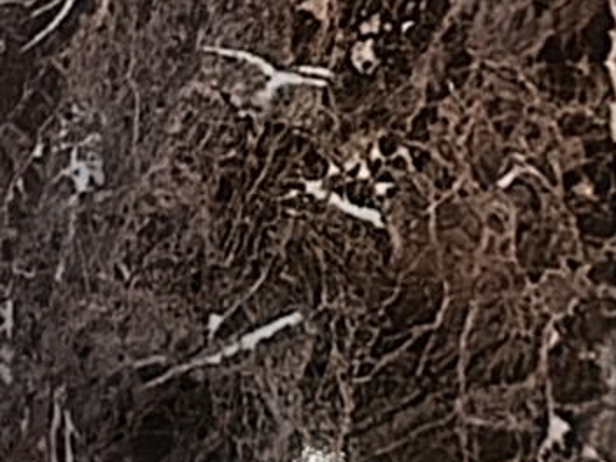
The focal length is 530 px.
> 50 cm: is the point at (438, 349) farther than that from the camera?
No
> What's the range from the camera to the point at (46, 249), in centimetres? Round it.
Roughly 27 cm
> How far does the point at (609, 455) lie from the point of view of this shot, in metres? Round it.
Roughly 0.22 m
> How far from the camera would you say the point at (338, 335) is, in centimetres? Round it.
Roughly 24 cm
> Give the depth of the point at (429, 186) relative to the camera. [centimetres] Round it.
Roughly 24 cm
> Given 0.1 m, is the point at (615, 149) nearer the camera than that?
No
